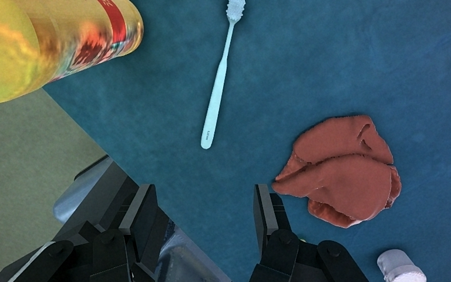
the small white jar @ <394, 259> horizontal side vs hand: Right
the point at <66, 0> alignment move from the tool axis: 81 mm left and 105 mm up
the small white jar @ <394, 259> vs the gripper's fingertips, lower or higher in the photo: Lower
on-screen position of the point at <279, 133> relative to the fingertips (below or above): Above
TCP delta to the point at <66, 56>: 78 mm left, 76 mm up and 31 mm forward
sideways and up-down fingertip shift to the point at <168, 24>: 51 mm left and 88 mm up
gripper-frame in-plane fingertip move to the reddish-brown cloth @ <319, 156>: 135 mm right and 69 mm down
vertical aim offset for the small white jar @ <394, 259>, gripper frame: 256 mm down
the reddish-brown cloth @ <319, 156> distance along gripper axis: 176 mm
